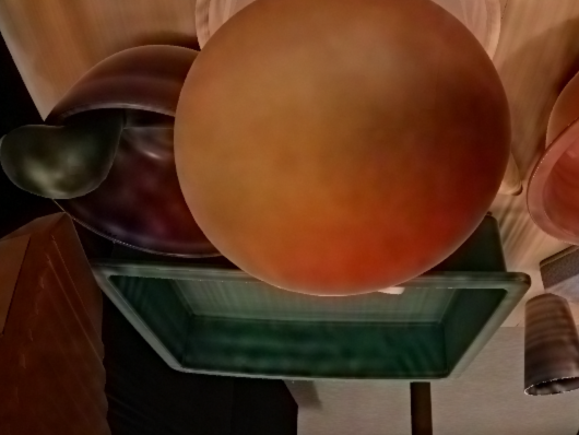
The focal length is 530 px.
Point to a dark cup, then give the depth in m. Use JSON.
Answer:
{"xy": [559, 349], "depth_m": 0.479}

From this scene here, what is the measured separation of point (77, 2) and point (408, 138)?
251 mm

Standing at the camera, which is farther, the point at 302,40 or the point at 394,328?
the point at 394,328

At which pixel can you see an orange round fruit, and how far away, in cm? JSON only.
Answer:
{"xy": [375, 140], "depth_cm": 8.5}

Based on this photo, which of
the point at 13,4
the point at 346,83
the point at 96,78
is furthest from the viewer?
the point at 13,4

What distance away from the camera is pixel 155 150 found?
0.350 metres

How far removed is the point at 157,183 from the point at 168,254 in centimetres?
5.0

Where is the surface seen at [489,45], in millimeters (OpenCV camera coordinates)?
(55, -48, 135)

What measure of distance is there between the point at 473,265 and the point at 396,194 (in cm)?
30.8

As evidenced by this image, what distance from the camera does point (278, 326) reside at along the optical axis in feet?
2.028

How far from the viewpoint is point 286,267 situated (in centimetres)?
10.2

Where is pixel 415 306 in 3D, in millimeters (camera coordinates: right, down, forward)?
(136, 98, 559)

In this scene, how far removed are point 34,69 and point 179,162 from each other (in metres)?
0.263

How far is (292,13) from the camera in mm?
92

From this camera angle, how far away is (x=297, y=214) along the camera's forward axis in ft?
0.301

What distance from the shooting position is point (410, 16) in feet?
0.294

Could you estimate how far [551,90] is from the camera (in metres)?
0.285

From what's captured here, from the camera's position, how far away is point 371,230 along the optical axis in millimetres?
92
